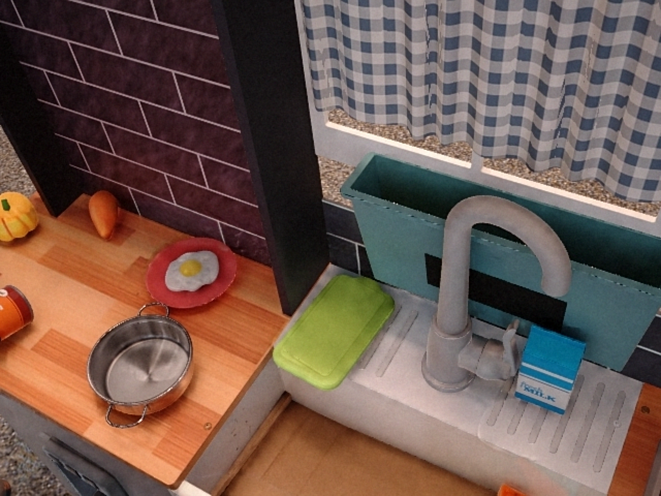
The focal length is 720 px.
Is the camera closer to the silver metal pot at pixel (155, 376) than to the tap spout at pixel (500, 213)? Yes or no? No
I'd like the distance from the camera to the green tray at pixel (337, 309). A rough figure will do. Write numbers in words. Seventy-one centimetres
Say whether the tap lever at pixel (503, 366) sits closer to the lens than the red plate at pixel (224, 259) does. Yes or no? Yes
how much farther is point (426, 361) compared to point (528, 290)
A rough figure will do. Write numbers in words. Ten centimetres
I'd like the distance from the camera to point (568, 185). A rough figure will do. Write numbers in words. One hundred fifty-four centimetres
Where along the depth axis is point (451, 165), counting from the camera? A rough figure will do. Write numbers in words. Fifty-seven centimetres
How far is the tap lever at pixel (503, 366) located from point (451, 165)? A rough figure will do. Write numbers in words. Seventeen centimetres
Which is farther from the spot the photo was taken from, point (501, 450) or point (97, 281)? Point (97, 281)
